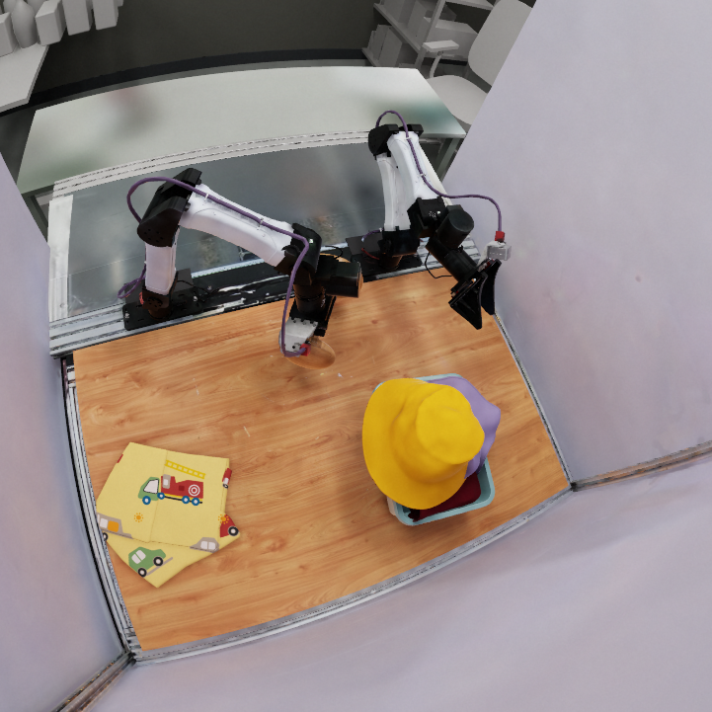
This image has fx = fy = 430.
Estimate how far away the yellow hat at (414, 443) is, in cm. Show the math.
Physical span ≈ 22.3 cm
Edges: (389, 497), (443, 385)
Span in pixels = sqrt((443 - 389)^2 + (497 - 385)^2) = 124 px
Distance from the camera = focal length * physical span / span in pixels = 430 * 22.3 / 124 = 77.3 cm
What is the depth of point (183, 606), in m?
0.699
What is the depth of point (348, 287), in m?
0.756
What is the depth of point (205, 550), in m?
0.754
